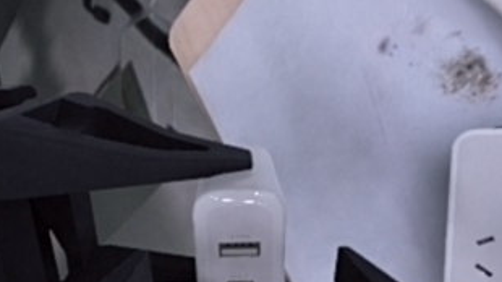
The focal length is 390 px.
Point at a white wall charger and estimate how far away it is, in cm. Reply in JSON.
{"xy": [225, 201], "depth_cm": 11.3}
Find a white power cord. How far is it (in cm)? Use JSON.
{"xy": [499, 4], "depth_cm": 20.4}
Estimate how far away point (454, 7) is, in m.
0.23
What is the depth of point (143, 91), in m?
1.42
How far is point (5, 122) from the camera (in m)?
0.11
